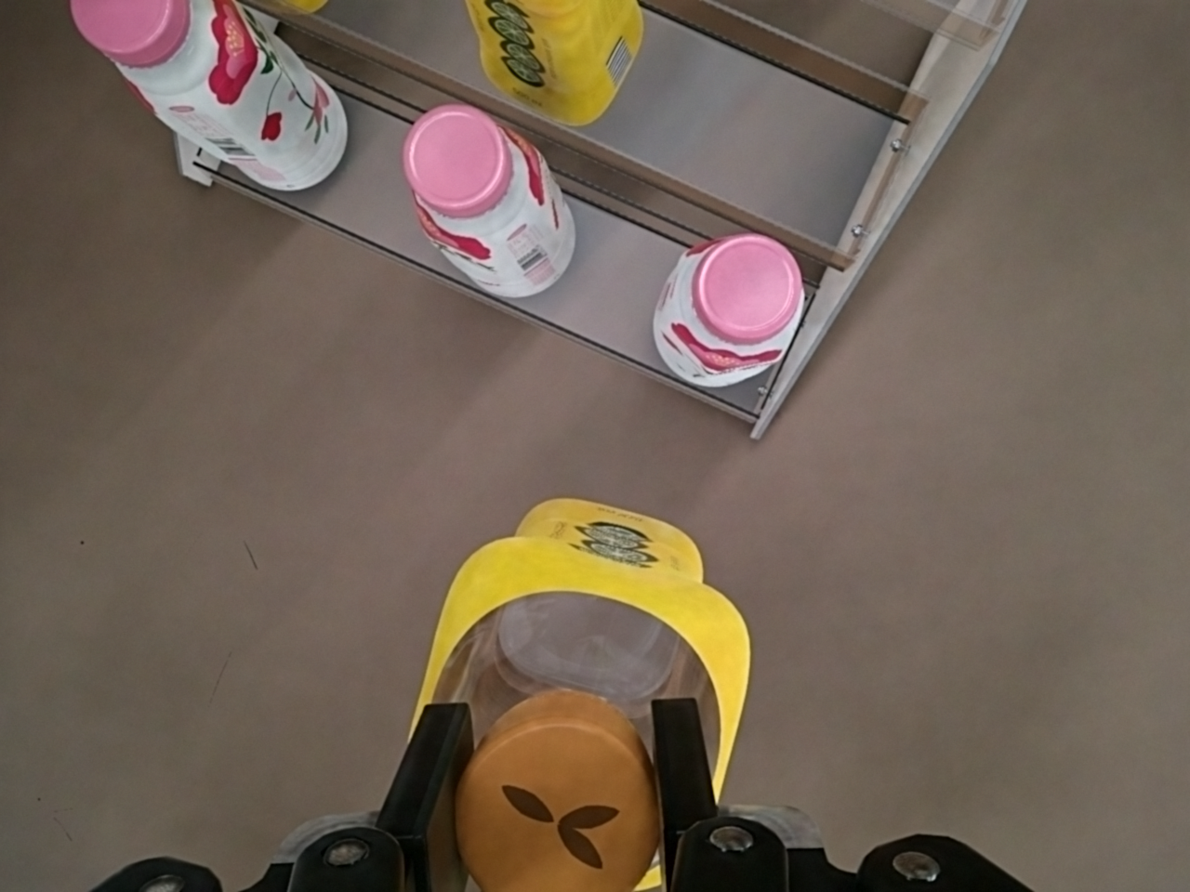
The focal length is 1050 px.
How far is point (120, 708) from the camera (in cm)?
61.6
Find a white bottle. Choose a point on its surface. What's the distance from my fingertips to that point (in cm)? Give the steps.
Where the fingertips would meet: at (563, 761), depth ≈ 16.3 cm
White bottle: at (214, 65), depth ≈ 43.5 cm
Ahead = object depth - fingertip depth = 43.5 - 16.3 = 27.2 cm
Right of the fingertips ≈ -15.2 cm
Down from the fingertips ≈ -20.6 cm
Total distance = √(ahead² + right² + down²) = √(27.2² + (-15.2)² + (-20.6)²) = 37.4 cm
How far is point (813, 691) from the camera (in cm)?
59.7
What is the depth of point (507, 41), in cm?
41.7
